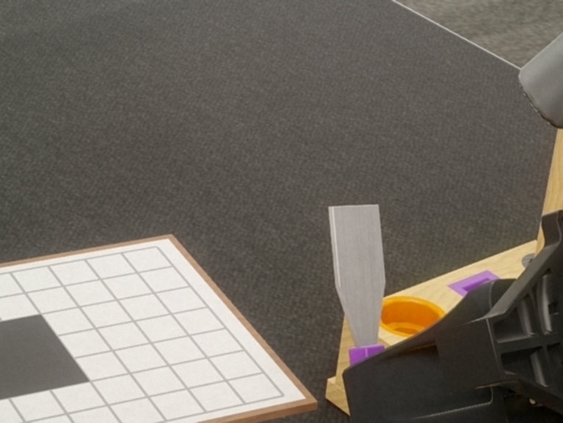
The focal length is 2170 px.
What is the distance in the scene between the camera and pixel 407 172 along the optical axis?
1235 mm

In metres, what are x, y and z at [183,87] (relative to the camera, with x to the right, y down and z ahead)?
(-0.059, -0.074, 1.300)

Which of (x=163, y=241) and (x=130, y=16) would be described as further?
(x=130, y=16)

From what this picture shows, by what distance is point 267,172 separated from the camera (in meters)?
1.219

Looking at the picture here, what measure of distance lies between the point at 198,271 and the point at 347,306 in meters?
0.177

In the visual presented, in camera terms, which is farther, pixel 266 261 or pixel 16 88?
pixel 16 88

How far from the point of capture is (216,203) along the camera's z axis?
1182 millimetres

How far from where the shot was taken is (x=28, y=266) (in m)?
0.919

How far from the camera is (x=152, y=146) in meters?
1.231

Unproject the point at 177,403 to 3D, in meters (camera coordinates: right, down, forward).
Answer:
(-0.040, 0.074, 0.843)

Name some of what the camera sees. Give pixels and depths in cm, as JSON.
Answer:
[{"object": "spreader", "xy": [362, 289], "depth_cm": 77.3}]

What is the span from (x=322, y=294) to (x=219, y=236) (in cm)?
7.3

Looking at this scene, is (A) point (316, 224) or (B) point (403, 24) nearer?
(A) point (316, 224)

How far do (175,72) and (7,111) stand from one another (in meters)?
0.118

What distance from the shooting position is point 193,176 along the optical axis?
1.206m

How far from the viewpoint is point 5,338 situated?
87.0 cm

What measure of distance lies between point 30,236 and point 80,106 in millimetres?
153

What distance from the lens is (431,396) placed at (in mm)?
745
